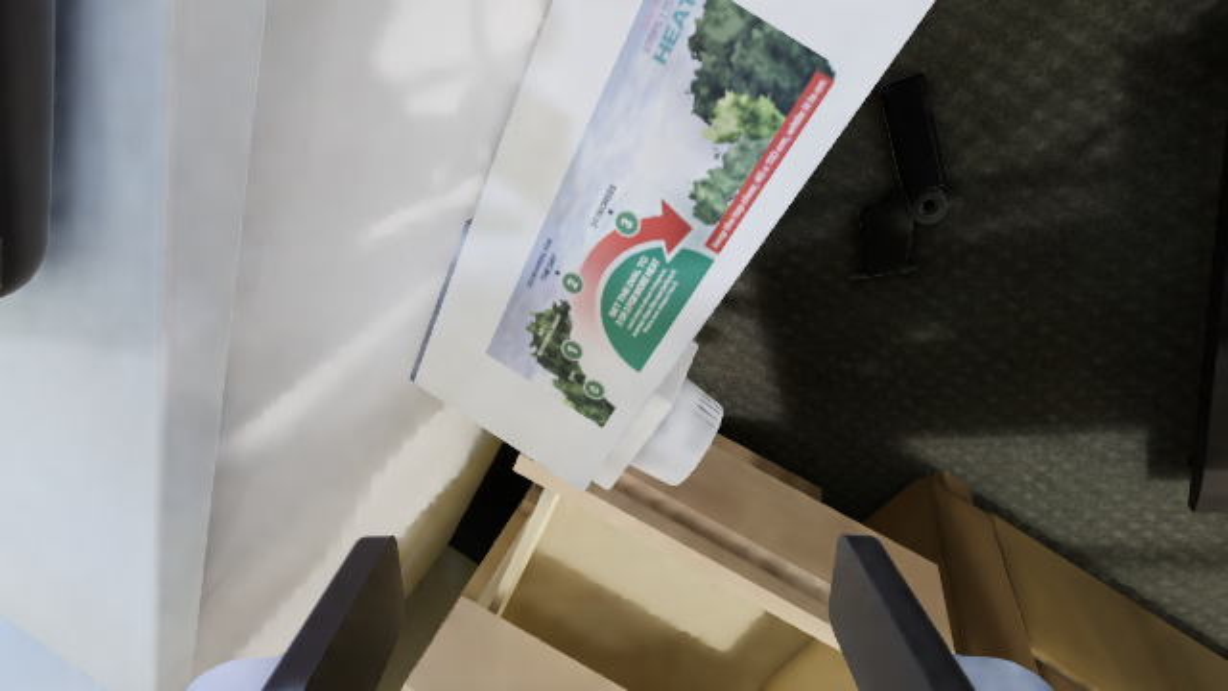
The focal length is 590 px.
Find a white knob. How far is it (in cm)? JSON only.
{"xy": [684, 452], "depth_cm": 33.2}
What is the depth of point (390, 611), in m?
0.11
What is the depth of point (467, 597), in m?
0.60
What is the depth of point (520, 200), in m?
0.28
